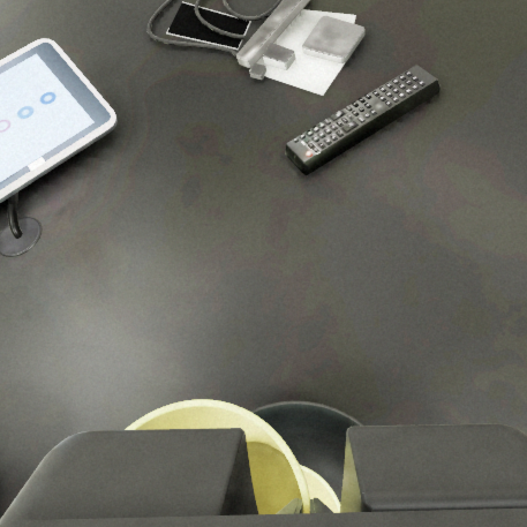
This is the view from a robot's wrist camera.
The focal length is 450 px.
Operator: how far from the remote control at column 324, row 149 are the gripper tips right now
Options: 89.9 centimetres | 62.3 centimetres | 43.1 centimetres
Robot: 43.1 centimetres
